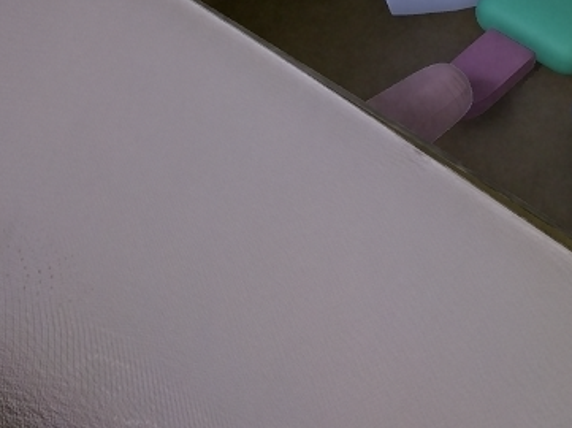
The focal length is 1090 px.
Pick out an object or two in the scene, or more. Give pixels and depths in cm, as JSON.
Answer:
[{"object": "mint-green earbud case", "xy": [566, 40], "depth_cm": 41.5}]

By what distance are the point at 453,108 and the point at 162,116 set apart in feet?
0.394

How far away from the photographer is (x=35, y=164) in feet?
1.051

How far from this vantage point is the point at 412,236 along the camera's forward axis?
0.271 metres

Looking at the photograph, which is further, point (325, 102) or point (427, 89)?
point (427, 89)

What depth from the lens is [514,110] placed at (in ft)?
1.370

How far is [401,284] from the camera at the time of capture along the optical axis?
0.887 ft

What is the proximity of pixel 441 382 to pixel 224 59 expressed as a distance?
105 mm

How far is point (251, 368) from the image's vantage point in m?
0.283

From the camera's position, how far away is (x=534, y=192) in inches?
15.48

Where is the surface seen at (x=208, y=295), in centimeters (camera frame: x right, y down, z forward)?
(-2.1, 2.2, 29.0)

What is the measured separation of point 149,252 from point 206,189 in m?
0.024

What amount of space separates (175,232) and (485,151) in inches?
6.03

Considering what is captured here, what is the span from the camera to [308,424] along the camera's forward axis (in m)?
0.275

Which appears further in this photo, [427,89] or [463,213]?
[427,89]

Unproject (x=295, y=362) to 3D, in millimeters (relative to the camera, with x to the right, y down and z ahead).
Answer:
(2, 38, 278)

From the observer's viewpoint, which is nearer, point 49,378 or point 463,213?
point 463,213

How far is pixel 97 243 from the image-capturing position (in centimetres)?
30.7
